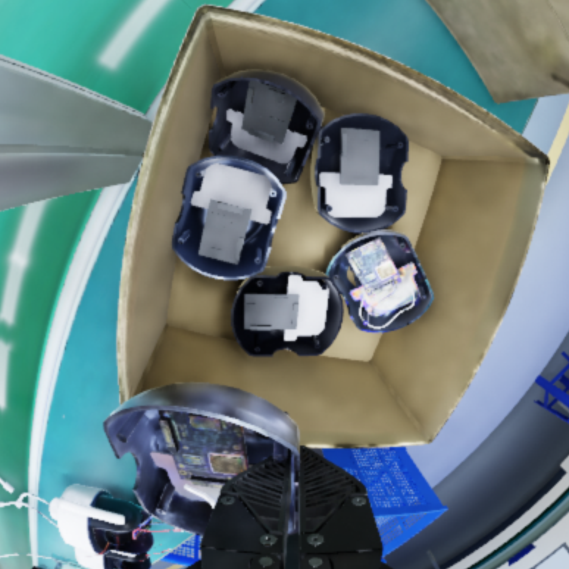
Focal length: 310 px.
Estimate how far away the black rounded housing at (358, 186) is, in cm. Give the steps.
True size: about 11.2 cm
Endpoints: (357, 232), (361, 113)
Apparent size = sqrt((361 - 357)^2 + (232 - 113)^2) = 119 px
Depth = focal length * true size / apparent size = 310 * 11.2 / 119 = 29.2 cm
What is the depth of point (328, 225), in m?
0.327
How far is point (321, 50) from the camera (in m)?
0.160
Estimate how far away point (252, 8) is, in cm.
25.5
